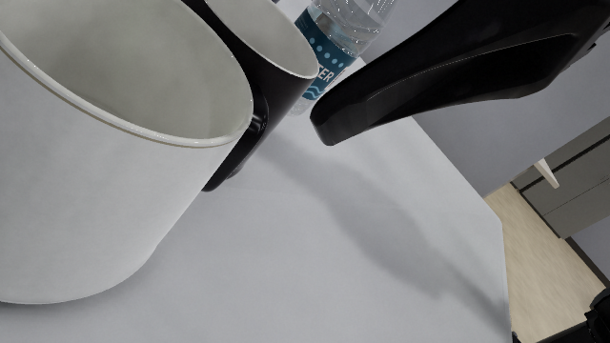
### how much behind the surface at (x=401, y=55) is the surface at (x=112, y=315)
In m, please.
0.053

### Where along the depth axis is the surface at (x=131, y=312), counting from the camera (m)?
0.156

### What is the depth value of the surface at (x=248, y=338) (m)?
0.187

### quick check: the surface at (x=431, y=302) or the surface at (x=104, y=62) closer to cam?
surface at (x=104, y=62)

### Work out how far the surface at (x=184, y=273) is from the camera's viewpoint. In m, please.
0.184

